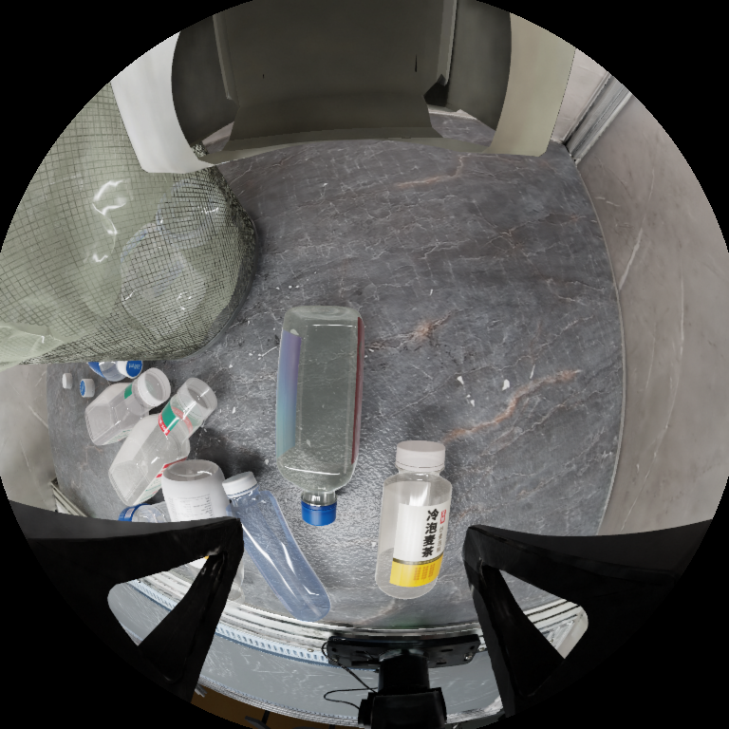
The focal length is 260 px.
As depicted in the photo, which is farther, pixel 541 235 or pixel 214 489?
pixel 541 235

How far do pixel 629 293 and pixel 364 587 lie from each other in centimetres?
52.5

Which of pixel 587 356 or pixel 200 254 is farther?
pixel 587 356

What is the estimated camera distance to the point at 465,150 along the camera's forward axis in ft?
0.04

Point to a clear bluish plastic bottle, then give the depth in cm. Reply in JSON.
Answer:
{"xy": [268, 524], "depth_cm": 19.4}

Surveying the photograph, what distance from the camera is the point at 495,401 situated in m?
0.23

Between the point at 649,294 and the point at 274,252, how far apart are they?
484 millimetres

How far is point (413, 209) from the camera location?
9.54 inches

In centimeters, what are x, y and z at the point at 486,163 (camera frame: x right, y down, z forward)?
(15.5, -25.5, 24.0)

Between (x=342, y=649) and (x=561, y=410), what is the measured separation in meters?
0.40

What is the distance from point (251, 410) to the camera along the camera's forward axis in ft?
0.80

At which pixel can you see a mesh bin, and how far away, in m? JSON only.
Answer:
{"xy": [251, 265], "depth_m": 0.237}

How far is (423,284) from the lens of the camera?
23.7 cm

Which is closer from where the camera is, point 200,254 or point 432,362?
point 200,254

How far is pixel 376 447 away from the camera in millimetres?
233

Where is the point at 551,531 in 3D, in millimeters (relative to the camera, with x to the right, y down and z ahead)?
(220, 196, 210)

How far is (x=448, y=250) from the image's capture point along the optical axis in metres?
0.24

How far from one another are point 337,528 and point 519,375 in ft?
0.78

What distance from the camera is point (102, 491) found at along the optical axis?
26.0 centimetres
